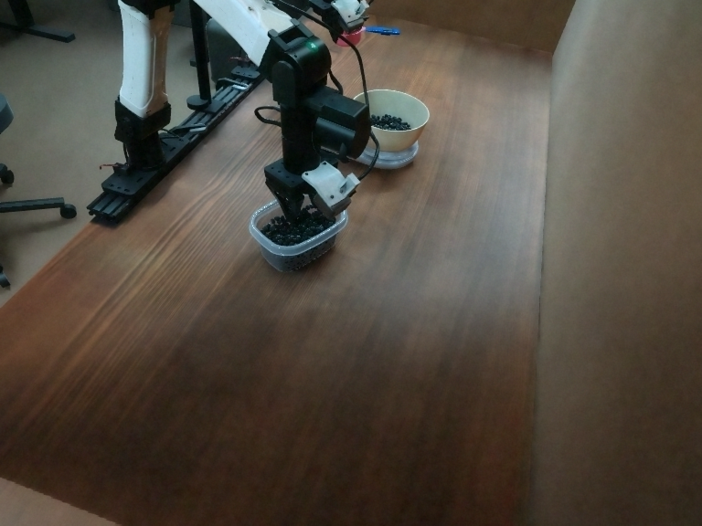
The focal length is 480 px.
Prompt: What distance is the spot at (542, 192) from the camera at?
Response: 104.5 centimetres

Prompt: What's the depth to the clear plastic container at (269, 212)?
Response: 82.9 centimetres

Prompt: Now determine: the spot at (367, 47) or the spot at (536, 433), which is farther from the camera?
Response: the spot at (367, 47)

